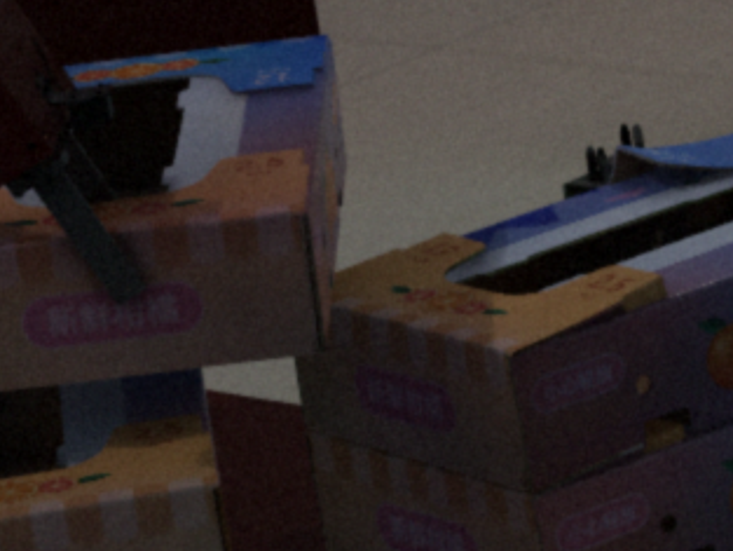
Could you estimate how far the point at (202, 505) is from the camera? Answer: 4.29 meters
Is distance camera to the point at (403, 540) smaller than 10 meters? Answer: Yep
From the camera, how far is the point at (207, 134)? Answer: 4.52 meters
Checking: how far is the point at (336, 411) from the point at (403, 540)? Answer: 0.10 meters
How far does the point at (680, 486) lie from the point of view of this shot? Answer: 4.53 meters
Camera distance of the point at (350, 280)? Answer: 4.64 meters
